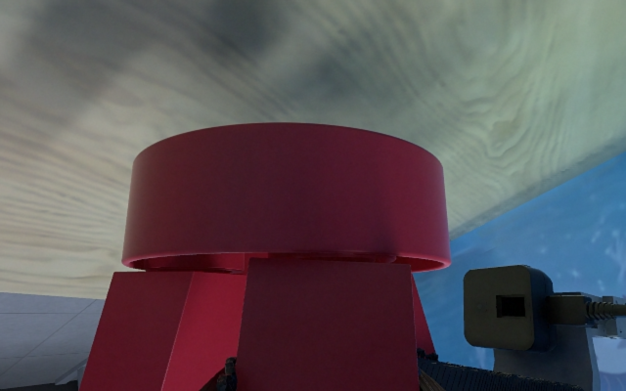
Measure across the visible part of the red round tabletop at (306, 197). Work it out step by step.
Physical span ≈ 8.4 cm
Endpoints: (128, 199), (446, 196)
Span in pixels = √((446 - 128)² + (199 - 196)²) = 318 px
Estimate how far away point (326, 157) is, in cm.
9.1
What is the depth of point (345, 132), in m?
0.09
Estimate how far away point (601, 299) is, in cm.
20.7
